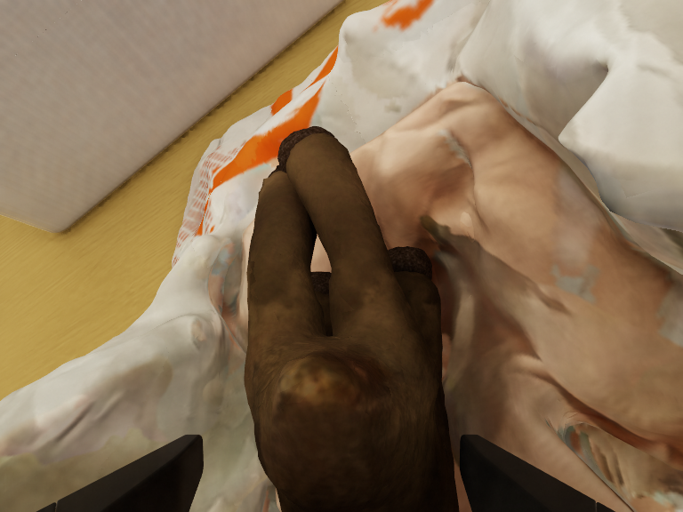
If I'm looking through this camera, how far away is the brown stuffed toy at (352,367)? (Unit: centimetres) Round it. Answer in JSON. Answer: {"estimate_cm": 8}
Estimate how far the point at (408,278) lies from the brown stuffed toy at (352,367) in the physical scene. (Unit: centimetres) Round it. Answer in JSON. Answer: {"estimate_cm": 7}
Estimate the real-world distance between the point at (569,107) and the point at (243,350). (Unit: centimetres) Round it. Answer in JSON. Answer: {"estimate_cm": 16}
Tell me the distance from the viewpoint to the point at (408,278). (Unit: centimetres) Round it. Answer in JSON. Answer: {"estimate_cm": 15}
